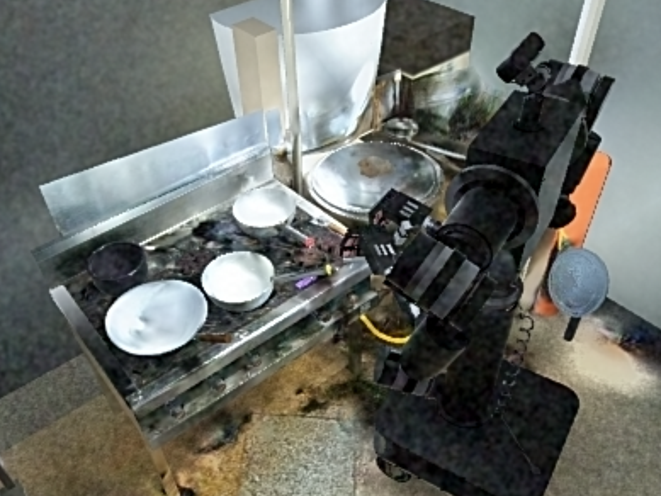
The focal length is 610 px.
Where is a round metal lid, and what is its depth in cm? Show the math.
Position in the image: (359, 189)
Edges: (316, 189), (433, 164)
Apparent span = √((433 - 316)² + (189 - 164)²) = 120 px
Real span ≈ 51.1 cm
Distance = focal length × real span / apparent span = 610 × 51.1 / 120 = 259.8 cm
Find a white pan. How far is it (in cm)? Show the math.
Position in the image: (155, 326)
Edges: (105, 325), (207, 309)
Apparent span = √((207 - 105)² + (325 - 309)²) = 103 px
Real span ≈ 32.5 cm
Distance = focal length × real span / apparent span = 610 × 32.5 / 103 = 192.5 cm
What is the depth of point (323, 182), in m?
2.564
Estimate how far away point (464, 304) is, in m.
1.180
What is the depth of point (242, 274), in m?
2.210
